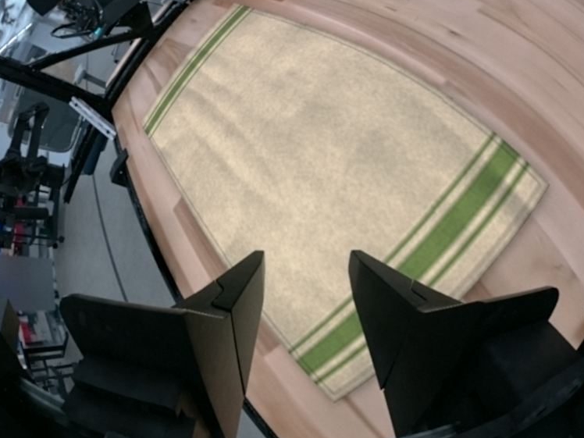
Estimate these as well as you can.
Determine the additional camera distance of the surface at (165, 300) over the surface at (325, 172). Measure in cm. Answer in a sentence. The depth of the surface at (165, 300) exceeds that of the surface at (325, 172) by 129.7 centimetres.
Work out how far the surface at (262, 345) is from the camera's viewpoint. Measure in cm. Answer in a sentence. The surface at (262, 345) lies at roughly 23.9 centimetres from the camera.
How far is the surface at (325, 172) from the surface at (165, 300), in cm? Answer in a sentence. Taking depth into account, the surface at (325, 172) and the surface at (165, 300) are 164.6 centimetres apart.
